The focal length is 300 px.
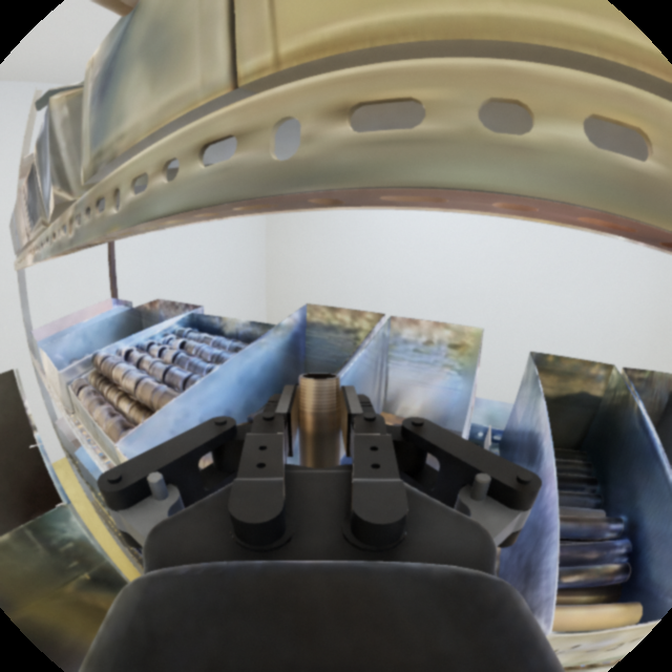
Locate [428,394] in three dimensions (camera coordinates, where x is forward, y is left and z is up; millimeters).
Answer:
(388, -127, -80)

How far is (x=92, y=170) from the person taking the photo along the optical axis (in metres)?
0.080

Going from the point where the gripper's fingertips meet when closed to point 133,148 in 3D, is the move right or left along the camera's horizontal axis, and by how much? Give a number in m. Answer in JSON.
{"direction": "left", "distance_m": 0.058}

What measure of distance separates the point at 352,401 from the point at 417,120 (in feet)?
0.381

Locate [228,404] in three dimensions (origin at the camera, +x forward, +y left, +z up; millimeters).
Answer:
(326, 126, -80)

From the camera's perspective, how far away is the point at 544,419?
20.4cm

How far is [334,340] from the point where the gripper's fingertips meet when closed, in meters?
0.287

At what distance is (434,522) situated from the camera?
5.8cm

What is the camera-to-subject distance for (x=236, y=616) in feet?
0.056

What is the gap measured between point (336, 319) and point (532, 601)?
0.393 meters

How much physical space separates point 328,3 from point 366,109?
0.041 metres

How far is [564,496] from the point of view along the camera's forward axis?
0.681 feet

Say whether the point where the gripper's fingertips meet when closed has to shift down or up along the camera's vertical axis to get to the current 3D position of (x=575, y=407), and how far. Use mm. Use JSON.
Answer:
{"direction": "down", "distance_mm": 52}

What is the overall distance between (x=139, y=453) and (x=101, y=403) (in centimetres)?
13.5

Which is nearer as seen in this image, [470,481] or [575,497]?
[470,481]

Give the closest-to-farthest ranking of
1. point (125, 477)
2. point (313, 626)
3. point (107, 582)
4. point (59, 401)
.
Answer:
point (313, 626) → point (125, 477) → point (107, 582) → point (59, 401)

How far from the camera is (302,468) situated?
83 mm

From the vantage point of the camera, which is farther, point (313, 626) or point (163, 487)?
point (163, 487)

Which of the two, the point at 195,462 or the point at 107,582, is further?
the point at 107,582

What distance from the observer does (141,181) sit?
0.131 metres

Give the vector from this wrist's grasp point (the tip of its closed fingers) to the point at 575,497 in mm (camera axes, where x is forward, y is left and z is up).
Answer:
(51, -254, -128)

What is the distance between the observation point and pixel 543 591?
92mm

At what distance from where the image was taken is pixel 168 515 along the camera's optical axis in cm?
6.3

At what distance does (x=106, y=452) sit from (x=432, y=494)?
38.0cm

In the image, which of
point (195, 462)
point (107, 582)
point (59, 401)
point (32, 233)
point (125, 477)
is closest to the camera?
point (125, 477)

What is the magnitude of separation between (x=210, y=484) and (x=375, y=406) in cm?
31.8

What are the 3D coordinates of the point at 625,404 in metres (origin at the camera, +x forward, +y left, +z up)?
(0.206, -0.312, -0.074)
